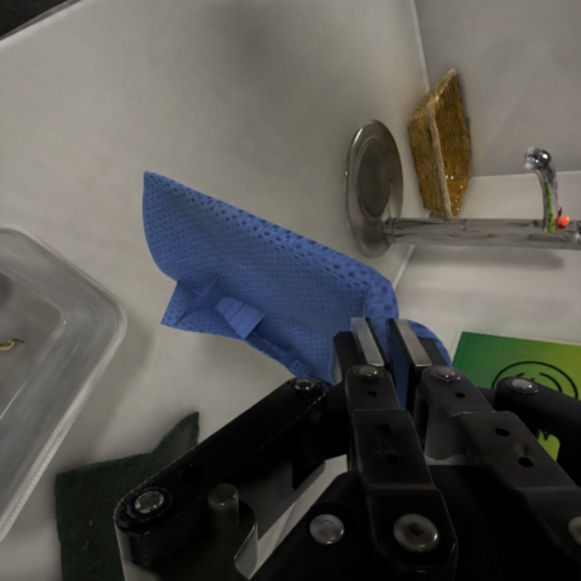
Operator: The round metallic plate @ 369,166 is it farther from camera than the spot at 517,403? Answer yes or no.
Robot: Yes
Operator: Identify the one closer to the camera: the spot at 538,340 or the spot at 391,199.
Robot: spot at 538,340
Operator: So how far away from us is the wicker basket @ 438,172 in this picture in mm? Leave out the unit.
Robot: 829
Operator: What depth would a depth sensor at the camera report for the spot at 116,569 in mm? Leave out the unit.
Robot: 371
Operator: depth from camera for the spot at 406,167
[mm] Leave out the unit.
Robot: 838
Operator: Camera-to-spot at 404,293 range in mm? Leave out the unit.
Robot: 811
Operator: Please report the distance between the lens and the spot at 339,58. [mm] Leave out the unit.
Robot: 616
